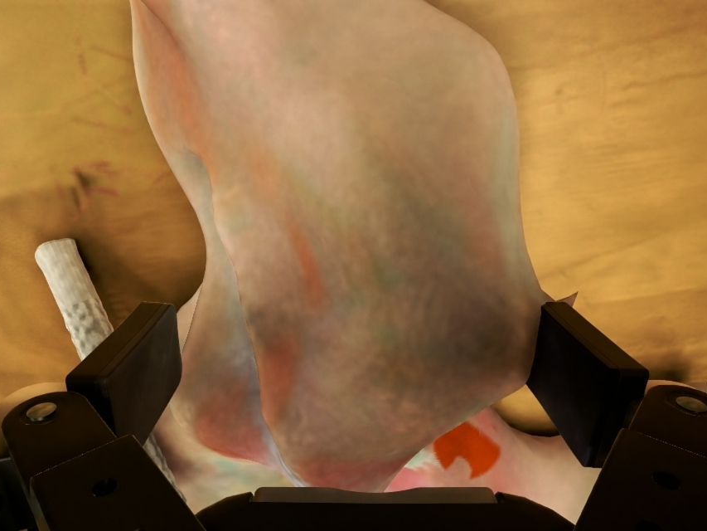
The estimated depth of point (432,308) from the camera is 102 millimetres.
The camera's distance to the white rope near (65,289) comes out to 163 millimetres.
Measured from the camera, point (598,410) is 92 millimetres away.
